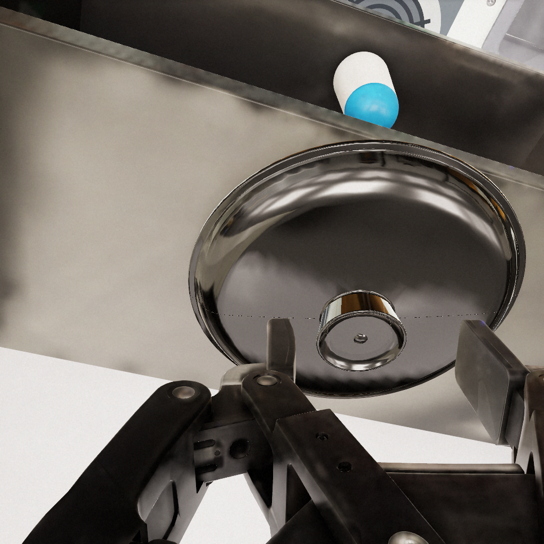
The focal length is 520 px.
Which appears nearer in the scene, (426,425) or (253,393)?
(253,393)

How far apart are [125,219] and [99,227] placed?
11mm

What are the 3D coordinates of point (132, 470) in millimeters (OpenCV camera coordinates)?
(-25, 36, 92)

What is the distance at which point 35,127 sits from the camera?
158mm

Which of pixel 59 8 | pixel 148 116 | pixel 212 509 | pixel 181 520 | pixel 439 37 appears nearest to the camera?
pixel 181 520

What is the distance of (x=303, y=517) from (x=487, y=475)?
3.6 centimetres

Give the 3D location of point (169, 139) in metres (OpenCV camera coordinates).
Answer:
(-0.032, -0.041, 0.161)

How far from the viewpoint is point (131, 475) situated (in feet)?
0.30

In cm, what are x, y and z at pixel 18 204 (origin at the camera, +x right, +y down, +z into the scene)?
(-8.7, -2.3, 17.6)

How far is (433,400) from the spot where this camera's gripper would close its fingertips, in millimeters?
93

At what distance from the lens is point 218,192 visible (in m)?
0.17

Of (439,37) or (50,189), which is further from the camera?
(439,37)

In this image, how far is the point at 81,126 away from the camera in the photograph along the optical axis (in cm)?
15.8

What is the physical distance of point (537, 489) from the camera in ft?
0.29

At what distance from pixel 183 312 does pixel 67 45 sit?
10.5 cm

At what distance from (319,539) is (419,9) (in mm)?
501

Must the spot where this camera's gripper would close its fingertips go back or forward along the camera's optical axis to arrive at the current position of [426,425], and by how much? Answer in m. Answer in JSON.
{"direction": "forward", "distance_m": 0.086}

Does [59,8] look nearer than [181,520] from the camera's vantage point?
No

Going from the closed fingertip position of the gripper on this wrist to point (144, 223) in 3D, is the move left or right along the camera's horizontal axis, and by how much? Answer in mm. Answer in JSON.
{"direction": "left", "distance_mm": 78}

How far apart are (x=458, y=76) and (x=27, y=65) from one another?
0.26 metres

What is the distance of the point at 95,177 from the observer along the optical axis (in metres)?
0.17

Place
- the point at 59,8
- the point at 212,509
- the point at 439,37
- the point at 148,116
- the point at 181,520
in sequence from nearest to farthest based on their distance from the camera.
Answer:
1. the point at 181,520
2. the point at 148,116
3. the point at 59,8
4. the point at 439,37
5. the point at 212,509

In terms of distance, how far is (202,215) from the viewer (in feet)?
0.59

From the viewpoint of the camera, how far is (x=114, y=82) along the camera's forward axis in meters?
0.15

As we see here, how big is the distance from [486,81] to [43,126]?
266mm

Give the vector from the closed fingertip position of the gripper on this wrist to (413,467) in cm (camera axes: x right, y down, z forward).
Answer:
(-0.6, 1.4, -7.5)

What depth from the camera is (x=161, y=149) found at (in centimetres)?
16.3
